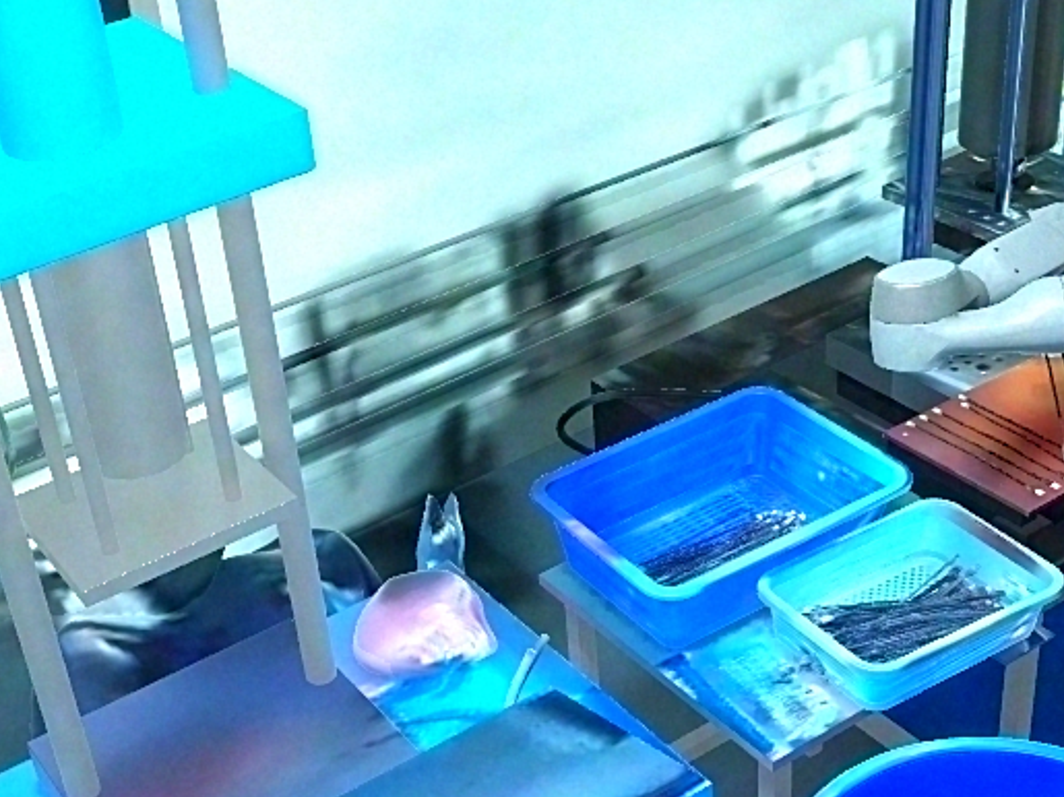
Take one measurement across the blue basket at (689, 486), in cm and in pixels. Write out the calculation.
Actual size ≈ 44.8 cm
Edges: (580, 577), (859, 438)
Size in the image = √((859 - 580)² + (577 - 438)²) = 312 px
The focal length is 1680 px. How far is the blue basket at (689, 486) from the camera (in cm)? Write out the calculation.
Depth = focal length · actual size / size in the image = 1680 · 44.8 / 312 = 241.2 cm
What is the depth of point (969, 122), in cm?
248.0
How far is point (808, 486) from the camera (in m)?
2.500
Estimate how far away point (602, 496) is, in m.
2.465
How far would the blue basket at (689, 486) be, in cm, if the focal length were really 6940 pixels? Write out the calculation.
Depth = focal length · actual size / size in the image = 6940 · 44.8 / 312 = 996.5 cm
